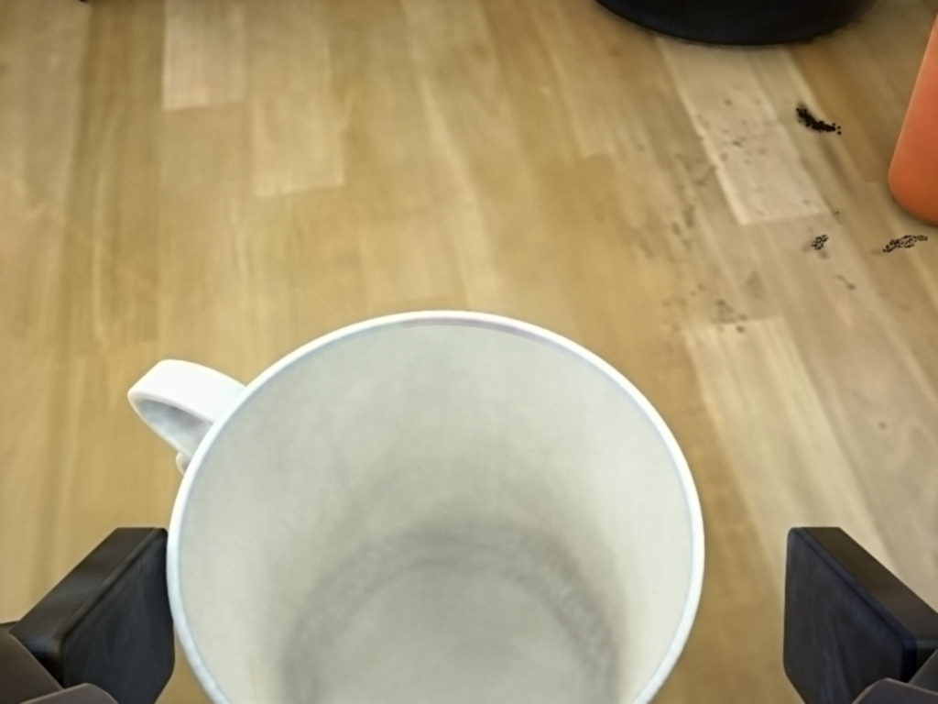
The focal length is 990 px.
Your fingertips get to the spot at (318, 128) if you move the hand 4.8 centimeters to the left, 7.8 centimeters up and 16.7 centimeters forward.
In the camera picture, the vertical way to aim at the spot at (525, 577) is down.
Measured sideways from the fingers, the position of the white mug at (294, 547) is 3.3 centimeters to the left.
Right now, the spot at (521, 553) is 5.3 centimeters from the gripper tips.
